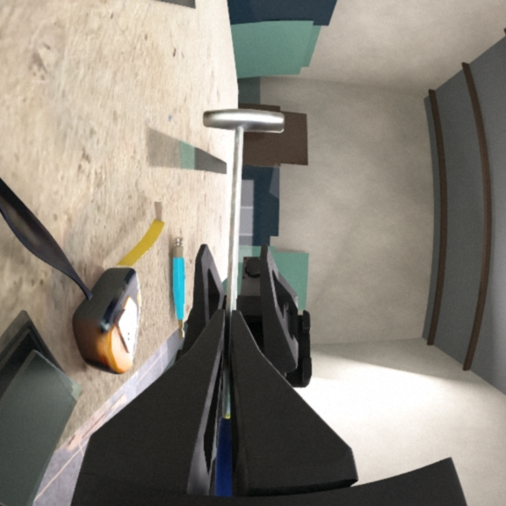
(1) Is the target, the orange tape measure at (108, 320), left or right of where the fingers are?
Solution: left
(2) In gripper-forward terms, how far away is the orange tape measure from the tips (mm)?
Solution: 42 mm
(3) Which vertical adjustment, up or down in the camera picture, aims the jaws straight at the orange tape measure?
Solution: down
